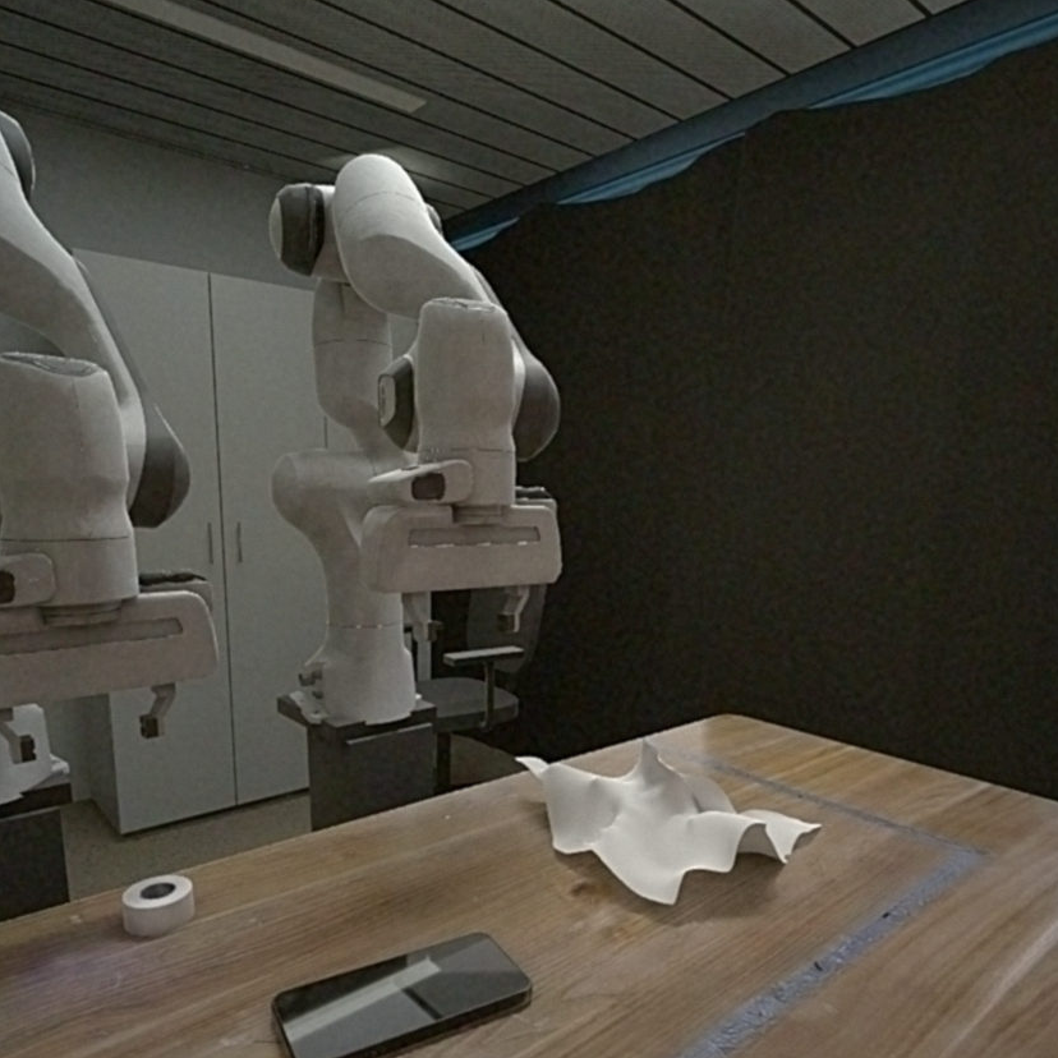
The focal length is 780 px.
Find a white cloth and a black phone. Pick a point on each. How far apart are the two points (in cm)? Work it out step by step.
White cloth: pixel (656, 819), depth ≈ 73.5 cm
Black phone: pixel (470, 989), depth ≈ 54.6 cm
Difference in the image plane ≈ 17.9 cm
Depth difference = 73.5 − 54.6 = 18.9 cm
Straight-line distance = √(difference in the image plane² + depth difference²) = √(17.9² + 18.9²) = 26.0 cm
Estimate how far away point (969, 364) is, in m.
1.959
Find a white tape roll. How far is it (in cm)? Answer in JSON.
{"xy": [153, 914], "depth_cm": 62.5}
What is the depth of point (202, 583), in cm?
65.9
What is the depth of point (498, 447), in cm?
67.6
